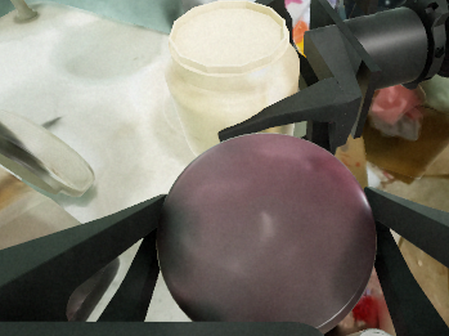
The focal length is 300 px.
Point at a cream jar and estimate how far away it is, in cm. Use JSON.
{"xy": [243, 52], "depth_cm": 17.7}
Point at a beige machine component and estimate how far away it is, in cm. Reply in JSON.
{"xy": [30, 160], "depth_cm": 17.0}
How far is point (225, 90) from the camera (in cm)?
17.2
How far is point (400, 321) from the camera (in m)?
0.09
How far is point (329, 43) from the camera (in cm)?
19.2
